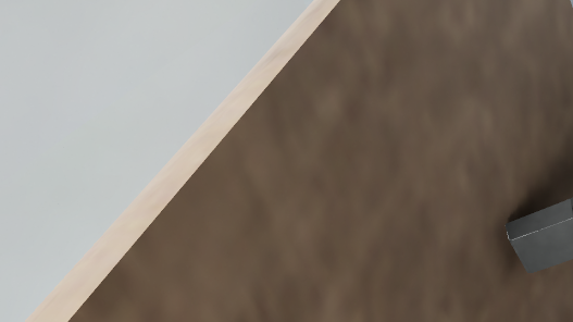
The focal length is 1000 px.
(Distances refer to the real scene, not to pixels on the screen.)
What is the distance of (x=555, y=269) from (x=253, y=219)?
137 mm

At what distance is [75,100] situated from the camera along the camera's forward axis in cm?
63.3

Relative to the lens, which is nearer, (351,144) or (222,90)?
(351,144)

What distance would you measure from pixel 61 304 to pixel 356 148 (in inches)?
3.27

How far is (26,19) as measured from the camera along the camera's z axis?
1.951 ft

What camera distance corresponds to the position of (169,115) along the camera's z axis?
68.0 centimetres

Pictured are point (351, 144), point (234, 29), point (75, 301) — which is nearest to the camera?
point (75, 301)

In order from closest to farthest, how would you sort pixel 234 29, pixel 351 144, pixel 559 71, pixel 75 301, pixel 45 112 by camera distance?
pixel 75 301, pixel 351 144, pixel 559 71, pixel 45 112, pixel 234 29

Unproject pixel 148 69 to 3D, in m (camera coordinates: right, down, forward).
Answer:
(-0.091, -0.060, 0.657)

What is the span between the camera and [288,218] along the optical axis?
217 millimetres

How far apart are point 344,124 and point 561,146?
0.108 m

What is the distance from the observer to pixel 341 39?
229mm

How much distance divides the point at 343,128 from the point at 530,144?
0.088 metres

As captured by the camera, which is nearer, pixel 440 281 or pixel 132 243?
pixel 132 243

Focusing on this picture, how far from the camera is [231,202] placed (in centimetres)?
20.4

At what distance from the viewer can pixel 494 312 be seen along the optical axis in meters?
0.283

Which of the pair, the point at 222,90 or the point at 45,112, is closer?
the point at 45,112

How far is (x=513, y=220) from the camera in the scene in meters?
0.289

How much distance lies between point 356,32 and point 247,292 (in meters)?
0.067

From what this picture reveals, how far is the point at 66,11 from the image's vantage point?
60.8 centimetres

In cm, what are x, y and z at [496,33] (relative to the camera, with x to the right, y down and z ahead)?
(5.9, -3.6, 27.9)

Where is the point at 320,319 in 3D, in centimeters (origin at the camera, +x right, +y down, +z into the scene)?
(0.8, 3.6, 22.6)

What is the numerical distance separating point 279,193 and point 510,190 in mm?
98
